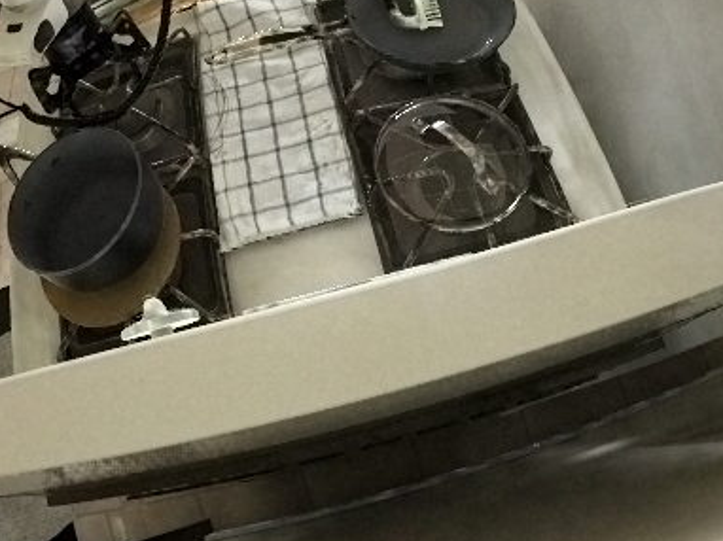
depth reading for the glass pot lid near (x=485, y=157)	544 mm.
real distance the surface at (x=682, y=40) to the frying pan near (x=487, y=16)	272 mm.
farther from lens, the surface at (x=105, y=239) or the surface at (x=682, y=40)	The surface at (x=105, y=239).
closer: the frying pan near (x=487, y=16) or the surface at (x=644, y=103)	The surface at (x=644, y=103).
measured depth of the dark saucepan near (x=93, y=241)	549 mm.
